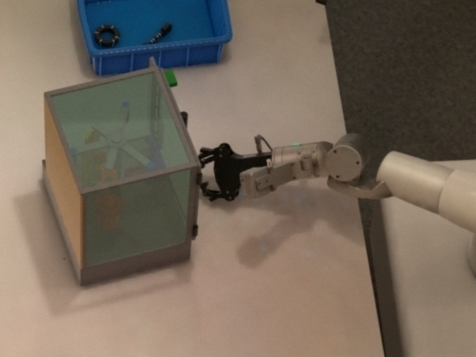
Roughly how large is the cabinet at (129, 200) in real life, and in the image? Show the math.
Real size ≈ 31.6 cm
Endpoints: (97, 80), (148, 268)
Size in the image = √((148 − 97)² + (268 − 80)²) = 195 px
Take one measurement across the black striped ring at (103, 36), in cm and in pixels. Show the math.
Real size ≈ 4.1 cm
Endpoints: (94, 36), (119, 36)
Size in the image = 119 − 94 = 25 px
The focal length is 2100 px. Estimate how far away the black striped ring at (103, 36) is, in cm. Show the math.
Distance = focal length × real size / size in the image = 2100 × 4.1 / 25 = 344.4 cm
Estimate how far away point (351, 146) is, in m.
3.222
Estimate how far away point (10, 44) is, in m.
3.535
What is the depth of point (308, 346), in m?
3.217
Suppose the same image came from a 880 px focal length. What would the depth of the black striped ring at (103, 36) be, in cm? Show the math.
Distance = focal length × real size / size in the image = 880 × 4.1 / 25 = 144.3 cm
